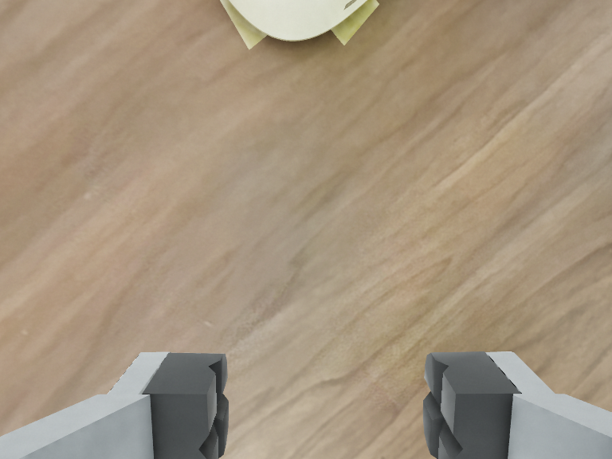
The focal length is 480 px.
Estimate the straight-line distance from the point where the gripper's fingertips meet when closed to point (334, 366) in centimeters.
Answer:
27.0

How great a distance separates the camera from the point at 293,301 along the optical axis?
1.138 ft

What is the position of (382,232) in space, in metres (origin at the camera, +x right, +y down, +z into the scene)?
(0.056, 0.002, 0.352)

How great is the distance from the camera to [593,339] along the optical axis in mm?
366

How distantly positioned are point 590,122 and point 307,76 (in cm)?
21.7

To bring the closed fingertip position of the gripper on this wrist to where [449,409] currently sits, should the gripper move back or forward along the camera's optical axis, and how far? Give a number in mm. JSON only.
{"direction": "back", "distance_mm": 17}

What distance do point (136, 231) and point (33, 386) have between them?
5.01 inches

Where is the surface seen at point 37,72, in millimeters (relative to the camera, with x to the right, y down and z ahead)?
(-184, -108, 330)

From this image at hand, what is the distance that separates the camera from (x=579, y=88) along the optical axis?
363 millimetres

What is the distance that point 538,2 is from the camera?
14.13 inches

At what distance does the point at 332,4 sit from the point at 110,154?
17.9 centimetres

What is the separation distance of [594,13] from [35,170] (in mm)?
422

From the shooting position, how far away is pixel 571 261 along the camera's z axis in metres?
0.364

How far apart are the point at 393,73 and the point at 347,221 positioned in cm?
11.2

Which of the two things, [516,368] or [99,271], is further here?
[99,271]

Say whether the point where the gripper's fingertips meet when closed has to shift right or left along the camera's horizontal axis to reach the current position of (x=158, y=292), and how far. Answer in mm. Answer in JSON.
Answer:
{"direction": "left", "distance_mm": 108}

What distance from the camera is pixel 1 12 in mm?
328

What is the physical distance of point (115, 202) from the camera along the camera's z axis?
0.335m

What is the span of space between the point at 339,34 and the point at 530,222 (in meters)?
0.198

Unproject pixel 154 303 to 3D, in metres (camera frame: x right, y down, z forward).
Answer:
(-0.107, 0.052, 0.339)

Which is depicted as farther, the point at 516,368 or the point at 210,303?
the point at 210,303

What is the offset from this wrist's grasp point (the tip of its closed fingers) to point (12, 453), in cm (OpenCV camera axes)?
(-3.7, -0.4, -3.5)

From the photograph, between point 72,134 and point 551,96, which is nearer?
point 72,134

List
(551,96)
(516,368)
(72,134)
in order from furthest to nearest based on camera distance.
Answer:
(551,96)
(72,134)
(516,368)

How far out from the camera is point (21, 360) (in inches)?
13.06

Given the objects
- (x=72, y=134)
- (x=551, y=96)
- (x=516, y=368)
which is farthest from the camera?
(x=551, y=96)

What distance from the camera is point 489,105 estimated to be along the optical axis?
35.7 cm
